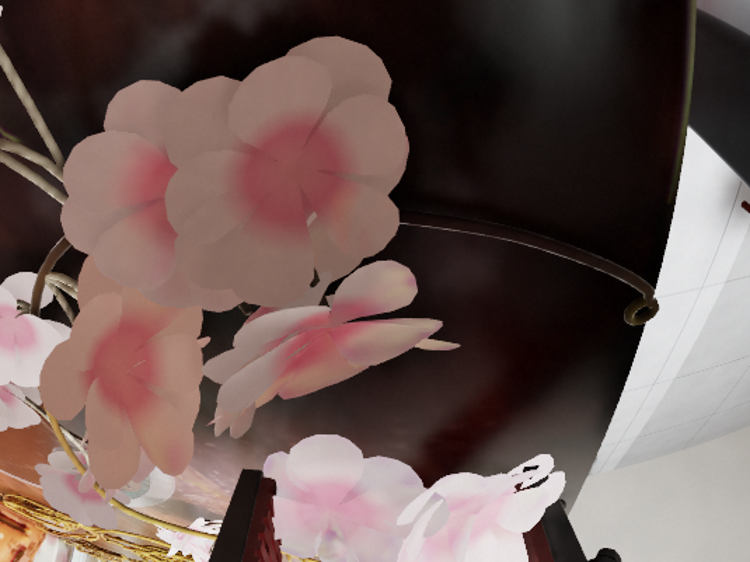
[request] Which horizontal and vertical shift centers the end effector on the large yellow wire coil at column 149, row 551 (centimetres)?
[reply] 22.2 centimeters to the left, 31.6 centimeters down.
[request] The large yellow wire coil at column 149, row 551: how far in front of the fingers, along the direction the hand points (centimetres)?
[reply] About 14.3 centimeters.
